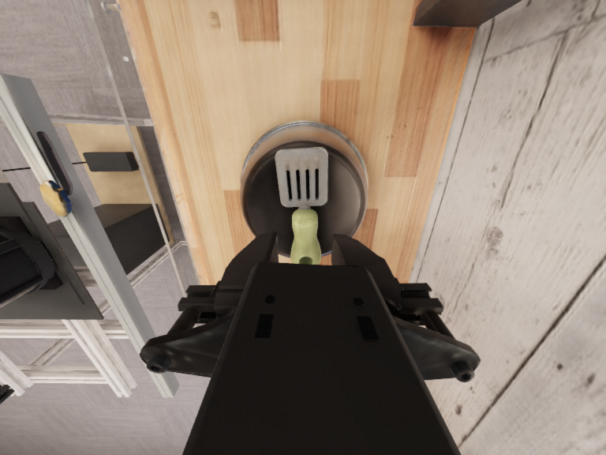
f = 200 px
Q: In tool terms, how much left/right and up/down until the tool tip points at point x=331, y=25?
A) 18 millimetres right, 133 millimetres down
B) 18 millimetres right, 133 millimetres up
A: B
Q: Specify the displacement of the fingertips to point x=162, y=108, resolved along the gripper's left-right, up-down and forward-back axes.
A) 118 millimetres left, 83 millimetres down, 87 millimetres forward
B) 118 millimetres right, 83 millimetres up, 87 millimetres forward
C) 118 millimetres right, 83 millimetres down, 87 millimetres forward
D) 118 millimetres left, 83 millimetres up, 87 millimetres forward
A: D
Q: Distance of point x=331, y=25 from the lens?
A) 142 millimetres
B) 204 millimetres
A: A
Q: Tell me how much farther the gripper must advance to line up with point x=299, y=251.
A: 19 millimetres
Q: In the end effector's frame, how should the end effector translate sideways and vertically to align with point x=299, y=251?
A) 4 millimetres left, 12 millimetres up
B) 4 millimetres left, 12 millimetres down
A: B
